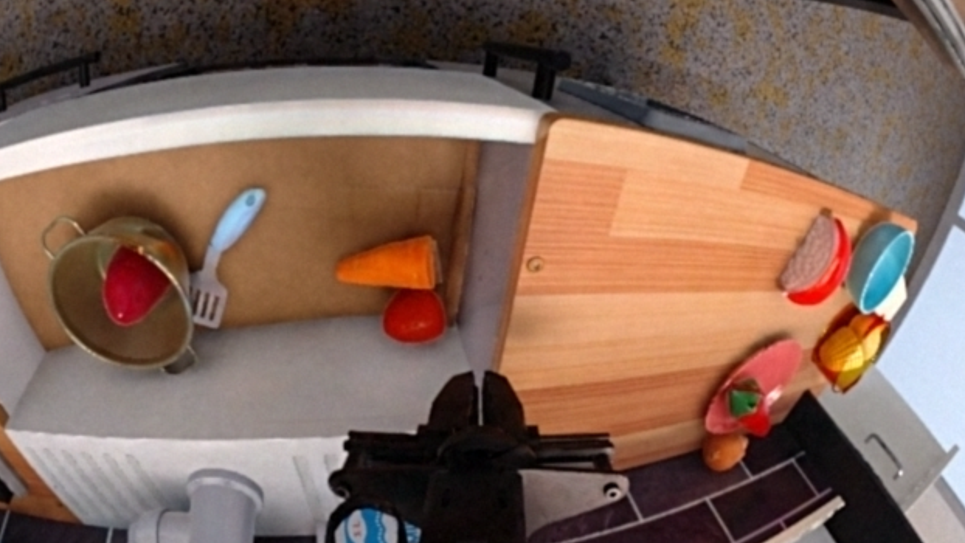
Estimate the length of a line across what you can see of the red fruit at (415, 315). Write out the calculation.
Physical size: about 3.8 cm
Edge pixels: (383, 315), (445, 315)
Apparent size = 445 - 383 = 62 px
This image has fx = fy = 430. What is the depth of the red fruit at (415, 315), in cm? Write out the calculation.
Depth = focal length * physical size / apparent size = 430 * 3.8 / 62 = 26.4 cm
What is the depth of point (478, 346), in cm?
24.7
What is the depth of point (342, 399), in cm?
23.0
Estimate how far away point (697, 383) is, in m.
0.272
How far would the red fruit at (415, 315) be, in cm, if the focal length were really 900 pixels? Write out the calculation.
Depth = focal length * physical size / apparent size = 900 * 3.8 / 62 = 55.2 cm
